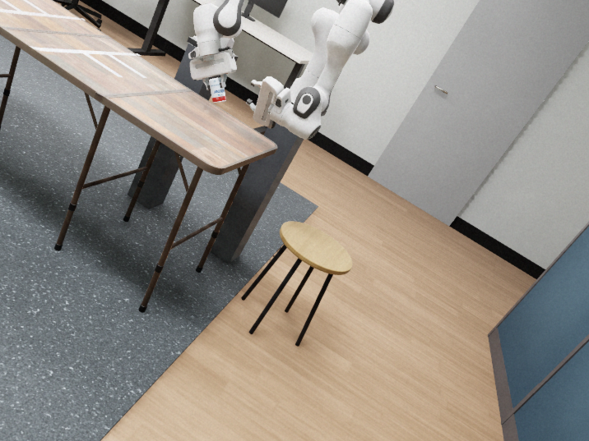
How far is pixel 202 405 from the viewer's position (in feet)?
6.030

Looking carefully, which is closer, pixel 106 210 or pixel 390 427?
pixel 390 427

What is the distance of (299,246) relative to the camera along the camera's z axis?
2210mm

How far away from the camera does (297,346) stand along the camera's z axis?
241.5 cm

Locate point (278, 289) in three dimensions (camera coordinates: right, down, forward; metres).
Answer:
(-0.068, 0.286, 2.258)

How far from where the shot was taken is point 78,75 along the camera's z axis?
1.833 metres

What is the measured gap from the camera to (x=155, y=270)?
1.992 metres

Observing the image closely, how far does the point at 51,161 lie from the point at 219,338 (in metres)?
1.293

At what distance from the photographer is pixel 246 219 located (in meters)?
2.600

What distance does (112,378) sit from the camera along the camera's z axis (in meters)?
1.719

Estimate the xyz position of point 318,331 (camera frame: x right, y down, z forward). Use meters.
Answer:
(0.114, 0.531, 2.613)

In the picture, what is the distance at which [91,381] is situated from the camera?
5.475ft

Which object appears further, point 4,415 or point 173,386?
point 173,386

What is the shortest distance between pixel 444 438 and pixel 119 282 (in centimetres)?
154.3

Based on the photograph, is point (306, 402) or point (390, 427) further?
point (390, 427)

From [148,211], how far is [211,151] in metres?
1.024

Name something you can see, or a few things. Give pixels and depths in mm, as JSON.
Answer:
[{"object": "stool", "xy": [313, 254], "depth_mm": 2217}]

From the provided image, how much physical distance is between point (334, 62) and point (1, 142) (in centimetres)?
167.3
